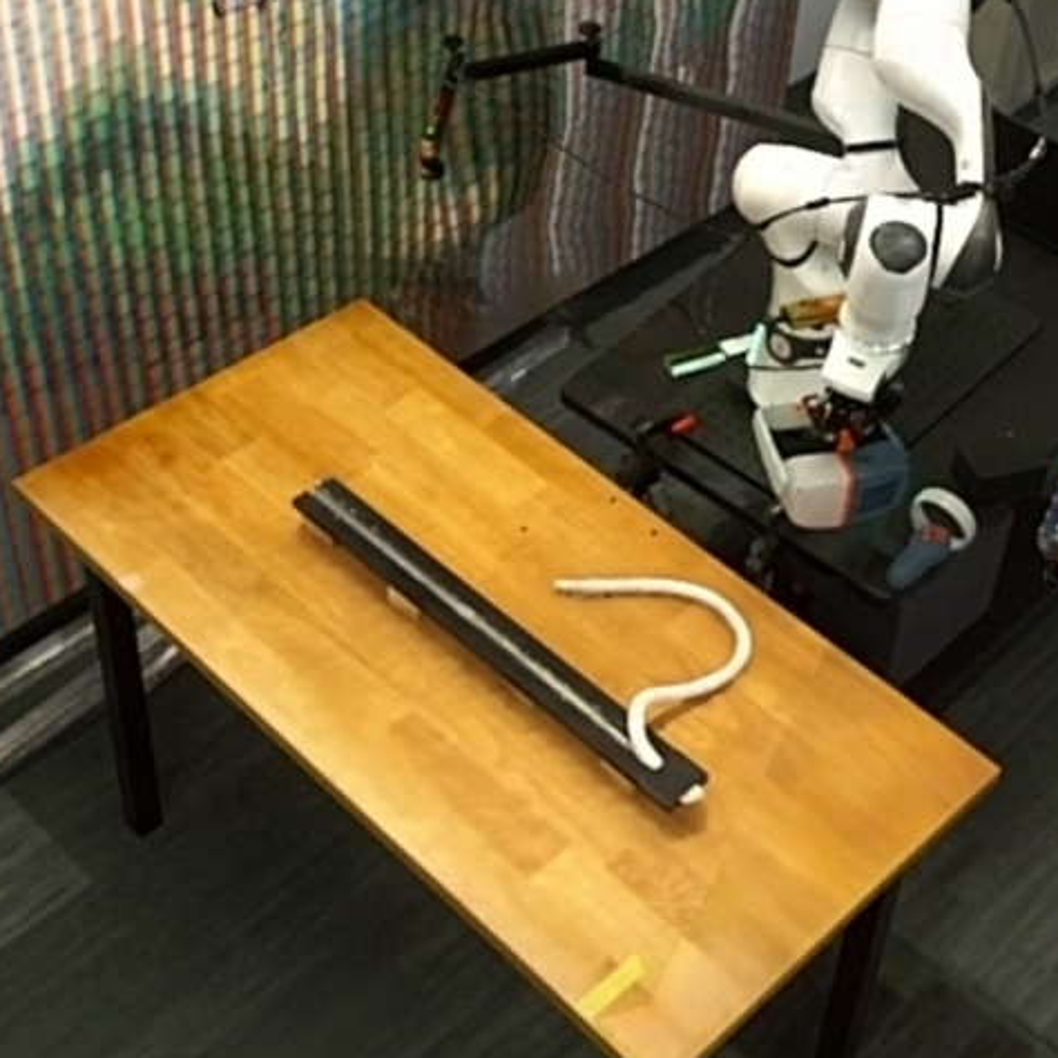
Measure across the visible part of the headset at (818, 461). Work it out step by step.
Real size ≈ 17.8 cm
Edges: (767, 474), (899, 441)
Size in pixels = √((899 − 767)² + (474 − 441)²) = 136 px
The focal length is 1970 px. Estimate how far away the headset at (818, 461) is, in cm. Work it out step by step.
Distance from the camera = focal length × real size / size in pixels = 1970 × 17.8 / 136 = 257.8 cm
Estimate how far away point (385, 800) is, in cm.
227.7
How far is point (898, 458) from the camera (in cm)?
247.3
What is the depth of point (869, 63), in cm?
252.6
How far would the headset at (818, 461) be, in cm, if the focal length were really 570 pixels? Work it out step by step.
Distance from the camera = focal length × real size / size in pixels = 570 × 17.8 / 136 = 74.6 cm
